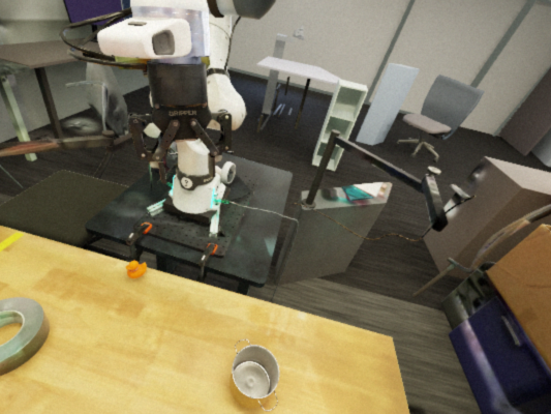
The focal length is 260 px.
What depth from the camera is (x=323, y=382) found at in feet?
1.931

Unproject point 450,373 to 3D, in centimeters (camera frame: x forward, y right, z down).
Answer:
(148.2, 94.8, 90.9)

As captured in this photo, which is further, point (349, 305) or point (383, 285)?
point (383, 285)

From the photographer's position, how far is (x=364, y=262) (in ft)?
6.633

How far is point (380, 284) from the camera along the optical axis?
74.19 inches

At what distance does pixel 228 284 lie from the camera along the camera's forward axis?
5.192 feet

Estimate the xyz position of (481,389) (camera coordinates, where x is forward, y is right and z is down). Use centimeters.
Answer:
(137.1, 102.6, 91.7)

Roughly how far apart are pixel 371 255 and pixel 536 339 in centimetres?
101.2

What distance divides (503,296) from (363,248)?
2.945 ft

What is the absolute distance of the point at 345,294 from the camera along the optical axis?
5.698 ft

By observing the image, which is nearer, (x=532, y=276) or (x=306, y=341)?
(x=306, y=341)

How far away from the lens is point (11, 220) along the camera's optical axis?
1.028 metres

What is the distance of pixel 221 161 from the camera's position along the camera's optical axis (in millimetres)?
1247

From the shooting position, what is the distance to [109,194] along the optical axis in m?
1.291

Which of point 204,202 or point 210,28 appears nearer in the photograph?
point 210,28

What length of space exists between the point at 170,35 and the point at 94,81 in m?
1.426

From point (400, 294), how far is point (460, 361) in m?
0.454
